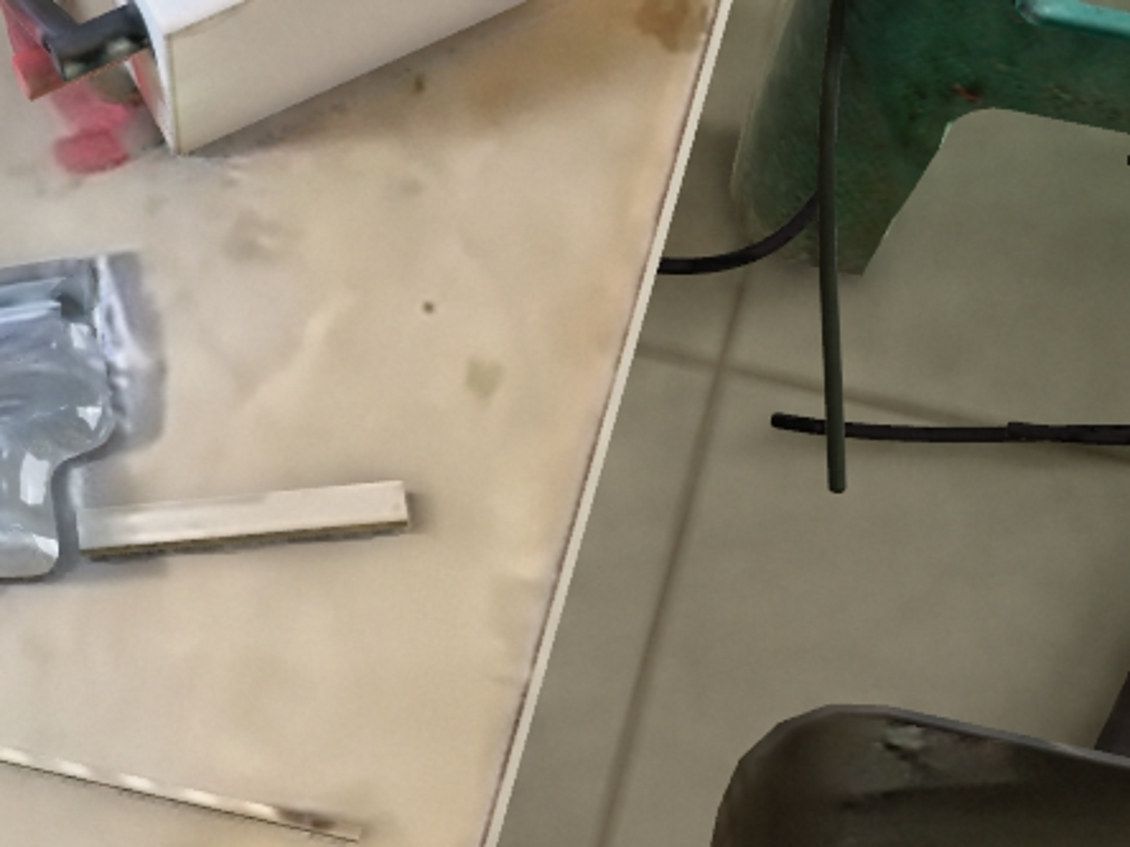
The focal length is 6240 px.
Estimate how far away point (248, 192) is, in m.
1.447
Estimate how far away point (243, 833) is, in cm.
138.7
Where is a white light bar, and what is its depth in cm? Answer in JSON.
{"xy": [179, 522], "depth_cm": 141.1}
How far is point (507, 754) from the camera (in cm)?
139.3
